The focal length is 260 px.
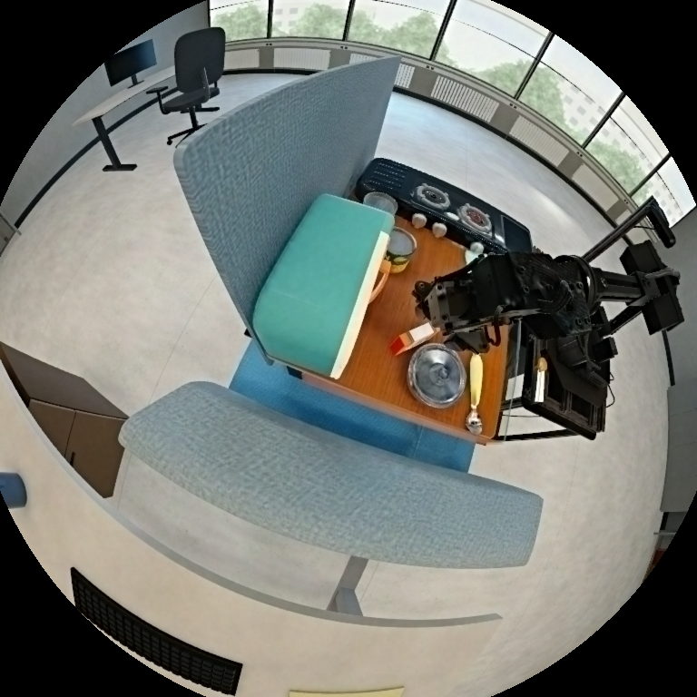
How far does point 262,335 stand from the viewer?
268 mm

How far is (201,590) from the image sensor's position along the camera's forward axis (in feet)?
0.70

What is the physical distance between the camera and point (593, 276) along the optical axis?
118 millimetres

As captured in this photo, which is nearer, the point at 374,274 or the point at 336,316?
the point at 336,316

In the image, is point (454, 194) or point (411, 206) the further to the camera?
point (454, 194)

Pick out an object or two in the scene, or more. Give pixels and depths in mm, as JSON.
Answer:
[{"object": "spoon", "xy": [476, 375], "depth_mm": 394}, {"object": "black stove", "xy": [388, 176], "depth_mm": 495}, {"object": "silver cookware", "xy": [441, 387], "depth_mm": 366}]

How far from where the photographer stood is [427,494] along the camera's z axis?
0.885ft

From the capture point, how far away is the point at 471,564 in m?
0.21

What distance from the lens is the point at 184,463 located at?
8.30 inches

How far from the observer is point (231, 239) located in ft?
0.59

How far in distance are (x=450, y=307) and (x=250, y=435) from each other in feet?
0.79

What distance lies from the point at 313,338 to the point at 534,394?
0.46 metres

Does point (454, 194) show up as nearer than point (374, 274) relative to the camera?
No

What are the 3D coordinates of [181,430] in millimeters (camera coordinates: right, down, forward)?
(-183, 90, 234)

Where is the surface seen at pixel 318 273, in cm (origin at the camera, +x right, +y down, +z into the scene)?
(-3.1, -7.6, 25.6)

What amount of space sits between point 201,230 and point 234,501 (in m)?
0.24

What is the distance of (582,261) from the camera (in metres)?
0.12

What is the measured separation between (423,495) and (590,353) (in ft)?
1.42
